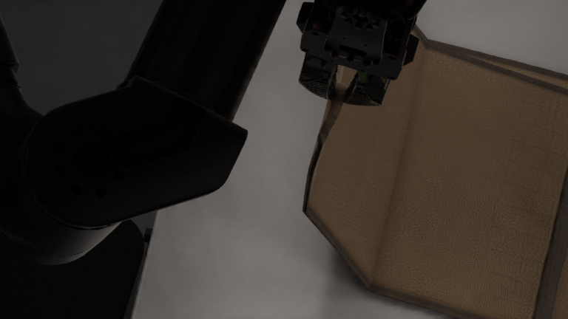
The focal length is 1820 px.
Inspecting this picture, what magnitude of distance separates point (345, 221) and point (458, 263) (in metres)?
0.119

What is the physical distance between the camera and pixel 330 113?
1502 mm

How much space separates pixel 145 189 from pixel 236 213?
22.72 inches

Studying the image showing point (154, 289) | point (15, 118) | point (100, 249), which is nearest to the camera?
point (15, 118)

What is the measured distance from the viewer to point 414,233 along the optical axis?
5.484 feet

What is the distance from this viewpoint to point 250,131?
172.4cm

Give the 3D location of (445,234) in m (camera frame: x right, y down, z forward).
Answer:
(0.149, 0.069, 1.677)

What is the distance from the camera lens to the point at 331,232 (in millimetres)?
1591

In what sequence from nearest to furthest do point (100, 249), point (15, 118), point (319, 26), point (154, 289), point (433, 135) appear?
point (15, 118) < point (319, 26) < point (154, 289) < point (433, 135) < point (100, 249)

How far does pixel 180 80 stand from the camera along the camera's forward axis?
45.04 inches

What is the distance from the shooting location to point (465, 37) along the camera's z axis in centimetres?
186.5

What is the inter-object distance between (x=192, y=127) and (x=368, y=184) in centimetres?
55.4

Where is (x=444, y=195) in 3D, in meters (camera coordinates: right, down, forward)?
(0.151, 0.034, 1.710)

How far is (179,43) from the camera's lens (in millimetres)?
1155

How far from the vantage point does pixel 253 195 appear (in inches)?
65.84

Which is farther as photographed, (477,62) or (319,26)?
(477,62)

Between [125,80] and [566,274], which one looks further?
[566,274]

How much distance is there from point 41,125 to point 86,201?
53mm

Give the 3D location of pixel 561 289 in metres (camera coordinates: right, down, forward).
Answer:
(0.253, 0.118, 1.661)

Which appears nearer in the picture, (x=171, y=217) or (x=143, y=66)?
(x=143, y=66)

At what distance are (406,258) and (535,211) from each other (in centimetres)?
14.7

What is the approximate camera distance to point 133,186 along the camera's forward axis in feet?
3.531

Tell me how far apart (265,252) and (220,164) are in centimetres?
53.8
